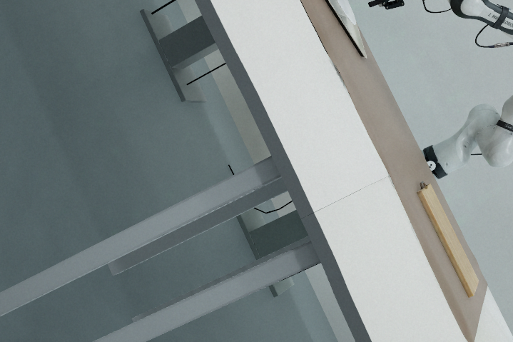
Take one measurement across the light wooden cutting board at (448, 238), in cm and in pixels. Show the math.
Real span ≈ 34.3 cm
Edges: (420, 182), (475, 292)
Span in the image = √((475 - 420)² + (292 - 182)²) = 123 px
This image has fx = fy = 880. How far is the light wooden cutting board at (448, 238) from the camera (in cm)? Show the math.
Depth = focal length × real span / span in the image = 880 × 34.3 / 123 = 245.4 cm
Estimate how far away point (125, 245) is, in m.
1.622
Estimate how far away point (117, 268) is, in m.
2.310
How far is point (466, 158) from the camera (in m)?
3.052
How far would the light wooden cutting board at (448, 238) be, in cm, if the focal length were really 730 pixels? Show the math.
Depth = focal length × real span / span in the image = 730 × 34.3 / 123 = 203.6 cm
